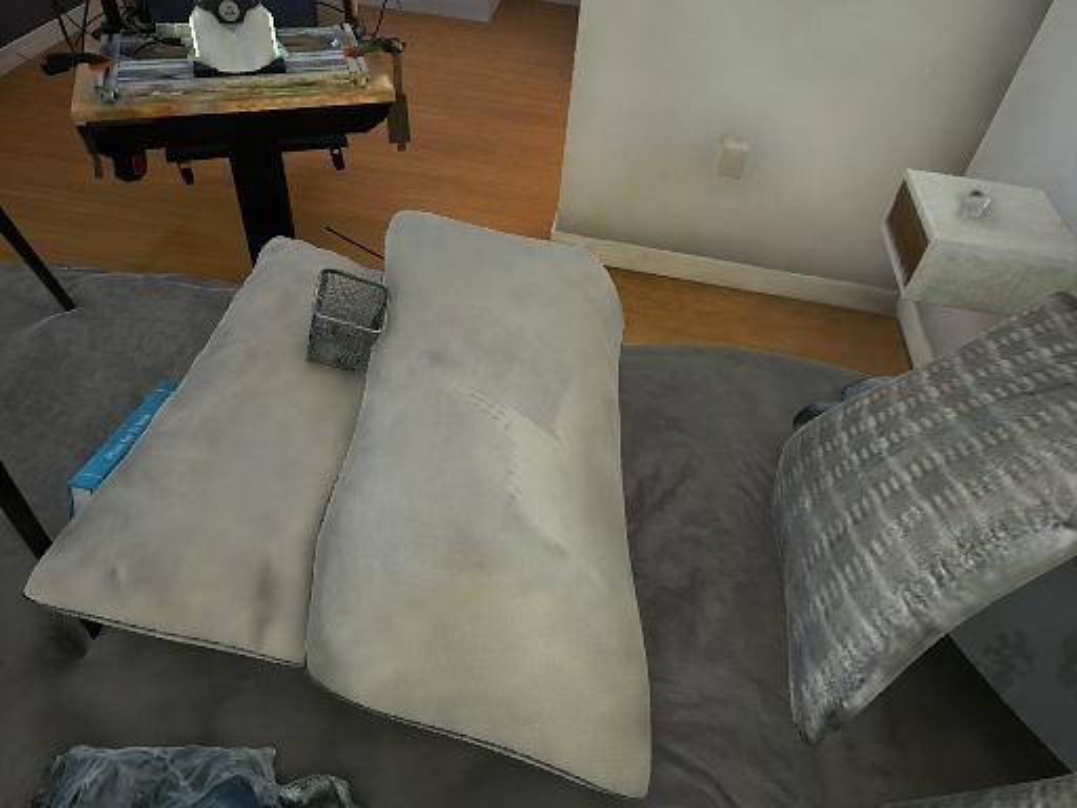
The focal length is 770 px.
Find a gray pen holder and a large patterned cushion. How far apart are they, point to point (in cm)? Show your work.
Gray pen holder: pixel (333, 356), depth ~ 109.8 cm
Large patterned cushion: pixel (991, 434), depth ~ 81.3 cm
Difference in the image plane ~ 77.8 cm
Depth difference = 109.8 - 81.3 = 28.5 cm
Total distance = sqrt(difference in the image plane**2 + depth difference**2) = sqrt(77.8**2 + 28.5**2) = 82.9 cm
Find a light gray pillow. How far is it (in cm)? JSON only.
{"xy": [434, 539], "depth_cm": 83.4}
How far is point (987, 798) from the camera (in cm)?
71.0
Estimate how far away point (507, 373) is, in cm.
97.9
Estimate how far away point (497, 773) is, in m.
0.918
